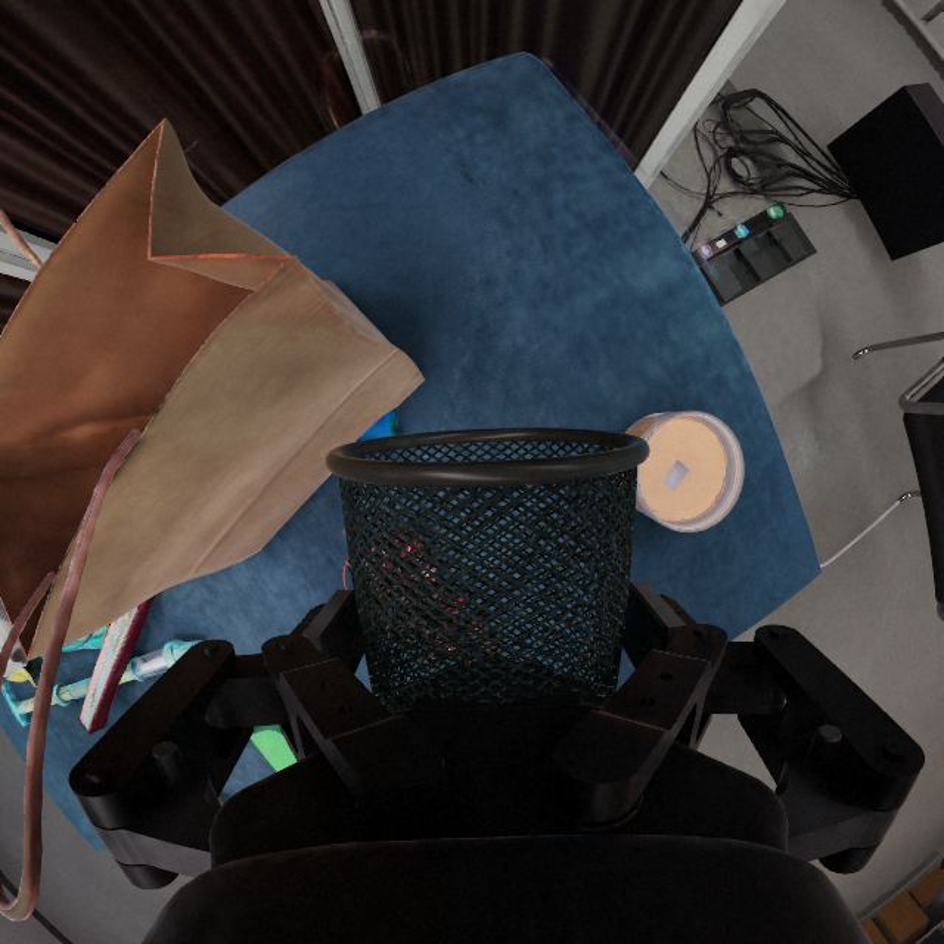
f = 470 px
For alignment with the dark red long box at (123,642), the direction of travel is left.
The gripper-frame vertical offset from the gripper line to the dark red long box at (123,642) comes out to 14.9 centimeters down.
For the fingertips to be even with the dark red long box at (123,642), the arm must advance 18.5 centimeters.
